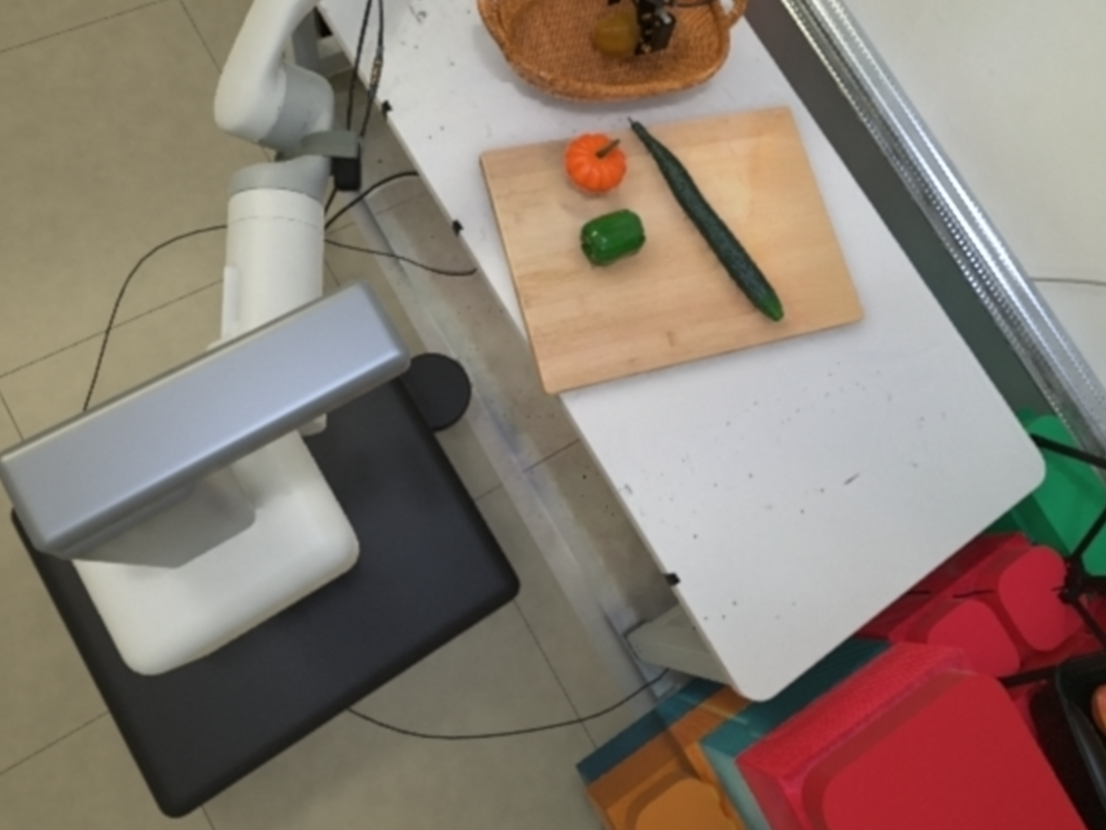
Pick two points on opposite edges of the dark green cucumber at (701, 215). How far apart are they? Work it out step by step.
True size ≈ 36.5 cm
Edges: (629, 117), (779, 320)
Size in pixels = √((779 − 629)² + (320 − 117)²) = 252 px
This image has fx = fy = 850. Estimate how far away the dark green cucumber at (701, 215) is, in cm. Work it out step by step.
Distance = focal length × true size / size in pixels = 850 × 36.5 / 252 = 123.1 cm
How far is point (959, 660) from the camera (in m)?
1.138
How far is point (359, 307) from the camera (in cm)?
49.3
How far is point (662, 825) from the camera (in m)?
1.223
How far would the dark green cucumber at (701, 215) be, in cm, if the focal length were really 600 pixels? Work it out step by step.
Distance = focal length × true size / size in pixels = 600 × 36.5 / 252 = 86.9 cm
